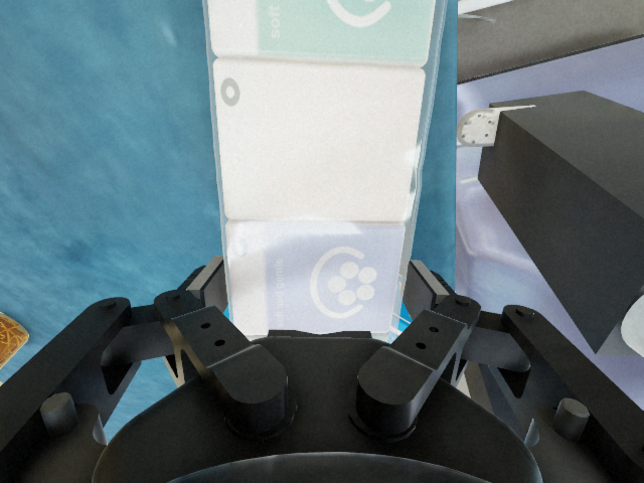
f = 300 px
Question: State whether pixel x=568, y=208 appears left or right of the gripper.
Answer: right

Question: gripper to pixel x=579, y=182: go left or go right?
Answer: right

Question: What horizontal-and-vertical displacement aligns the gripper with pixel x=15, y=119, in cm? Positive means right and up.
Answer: (-20.4, 7.7)

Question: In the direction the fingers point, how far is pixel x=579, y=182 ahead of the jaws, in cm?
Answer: 15.2

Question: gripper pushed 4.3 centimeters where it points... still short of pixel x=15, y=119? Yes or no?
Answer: yes

